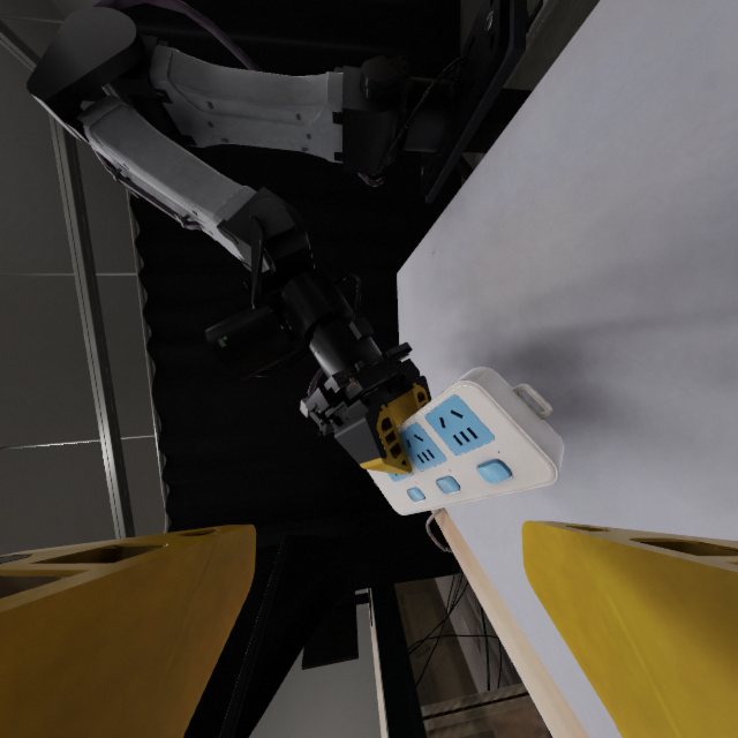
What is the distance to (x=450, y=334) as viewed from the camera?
1.122 feet

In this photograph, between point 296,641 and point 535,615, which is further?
point 296,641

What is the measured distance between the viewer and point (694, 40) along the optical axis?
0.328ft

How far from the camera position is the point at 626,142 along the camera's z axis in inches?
4.91

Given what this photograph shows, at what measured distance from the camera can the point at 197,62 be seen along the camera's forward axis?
23.6 centimetres

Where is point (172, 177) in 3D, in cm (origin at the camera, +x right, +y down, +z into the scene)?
(-19.1, -18.7, 21.3)

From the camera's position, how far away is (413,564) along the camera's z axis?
1.342 metres

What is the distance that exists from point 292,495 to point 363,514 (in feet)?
1.541

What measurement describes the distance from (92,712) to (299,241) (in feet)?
0.753

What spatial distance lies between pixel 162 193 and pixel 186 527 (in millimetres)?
1838

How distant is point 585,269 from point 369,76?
29.1 centimetres

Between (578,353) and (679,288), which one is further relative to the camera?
(578,353)

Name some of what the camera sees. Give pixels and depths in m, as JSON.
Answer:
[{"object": "white power strip", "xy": [497, 438], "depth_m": 0.125}]

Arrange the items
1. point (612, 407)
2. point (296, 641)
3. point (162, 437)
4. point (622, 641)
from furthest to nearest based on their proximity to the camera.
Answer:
1. point (162, 437)
2. point (296, 641)
3. point (612, 407)
4. point (622, 641)

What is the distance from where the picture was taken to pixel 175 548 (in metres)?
0.036

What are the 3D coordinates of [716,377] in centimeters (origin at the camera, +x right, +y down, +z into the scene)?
(15.7, 0.4, 9.9)

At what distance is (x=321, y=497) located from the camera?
1.434 m

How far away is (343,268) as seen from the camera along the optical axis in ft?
4.485
